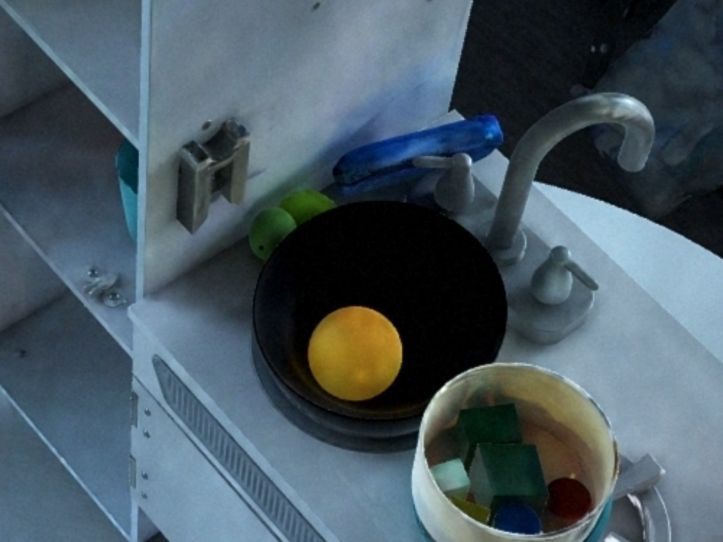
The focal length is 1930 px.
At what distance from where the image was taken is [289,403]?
1282 mm

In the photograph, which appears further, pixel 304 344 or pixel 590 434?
pixel 304 344

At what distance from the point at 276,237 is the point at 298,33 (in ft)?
0.550

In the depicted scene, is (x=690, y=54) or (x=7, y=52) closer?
(x=7, y=52)

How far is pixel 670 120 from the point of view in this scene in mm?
2948

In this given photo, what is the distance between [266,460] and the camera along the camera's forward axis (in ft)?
4.130

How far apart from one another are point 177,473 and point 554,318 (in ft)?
1.010

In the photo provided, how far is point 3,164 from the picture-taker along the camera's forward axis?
1480mm

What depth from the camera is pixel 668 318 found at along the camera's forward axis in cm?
135.9

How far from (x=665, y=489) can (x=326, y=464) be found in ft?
0.742

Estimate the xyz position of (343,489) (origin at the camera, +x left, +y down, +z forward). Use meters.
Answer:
(0.012, 0.142, 1.252)

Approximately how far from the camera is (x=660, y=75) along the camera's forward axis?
2.946 meters

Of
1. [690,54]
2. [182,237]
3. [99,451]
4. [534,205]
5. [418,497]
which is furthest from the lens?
[690,54]

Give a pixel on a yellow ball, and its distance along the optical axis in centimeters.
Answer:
[343, 338], 126.8 centimeters

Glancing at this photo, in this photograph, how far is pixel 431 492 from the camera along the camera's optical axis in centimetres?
116.8

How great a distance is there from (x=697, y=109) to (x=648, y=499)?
5.724ft

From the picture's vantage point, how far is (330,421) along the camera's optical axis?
4.109 ft

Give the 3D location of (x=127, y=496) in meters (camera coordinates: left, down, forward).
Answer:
(0.200, 0.193, 1.654)
